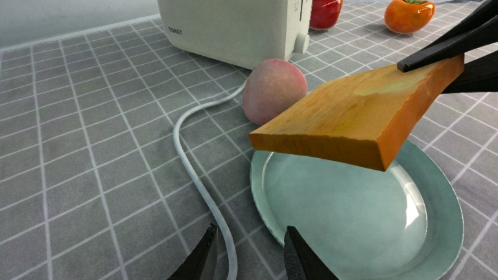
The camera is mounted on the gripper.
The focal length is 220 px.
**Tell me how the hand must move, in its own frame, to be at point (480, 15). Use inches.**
6 to the right, 5 up, 2 forward

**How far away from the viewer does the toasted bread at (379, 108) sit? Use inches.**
5

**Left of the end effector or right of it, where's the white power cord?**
left

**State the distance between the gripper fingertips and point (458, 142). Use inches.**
11

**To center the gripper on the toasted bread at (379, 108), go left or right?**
right

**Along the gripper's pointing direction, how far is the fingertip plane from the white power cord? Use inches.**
2

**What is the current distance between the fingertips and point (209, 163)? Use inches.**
5

